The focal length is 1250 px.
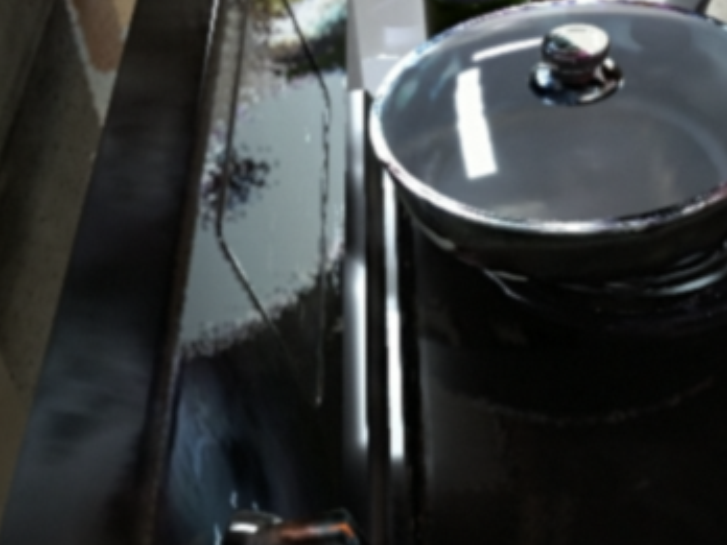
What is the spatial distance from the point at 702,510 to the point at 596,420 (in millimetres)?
84

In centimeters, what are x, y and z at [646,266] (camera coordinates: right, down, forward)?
(17.0, -0.3, 76.3)

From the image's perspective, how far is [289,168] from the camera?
55.9cm

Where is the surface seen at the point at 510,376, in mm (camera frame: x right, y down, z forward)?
(89, 63, 755)

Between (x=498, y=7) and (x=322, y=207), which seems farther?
(x=498, y=7)

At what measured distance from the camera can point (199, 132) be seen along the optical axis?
1.509ft

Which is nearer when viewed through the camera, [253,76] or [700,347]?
[253,76]

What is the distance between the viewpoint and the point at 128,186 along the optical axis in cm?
43.8

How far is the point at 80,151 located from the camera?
692 millimetres

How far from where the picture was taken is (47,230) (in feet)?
2.030

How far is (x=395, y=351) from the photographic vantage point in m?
0.767

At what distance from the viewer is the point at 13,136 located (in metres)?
0.583

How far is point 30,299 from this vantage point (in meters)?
0.583

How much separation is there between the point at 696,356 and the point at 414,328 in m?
0.172

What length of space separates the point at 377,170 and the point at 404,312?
152 mm

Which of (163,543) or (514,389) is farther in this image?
(514,389)

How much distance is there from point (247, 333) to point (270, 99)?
15.5cm
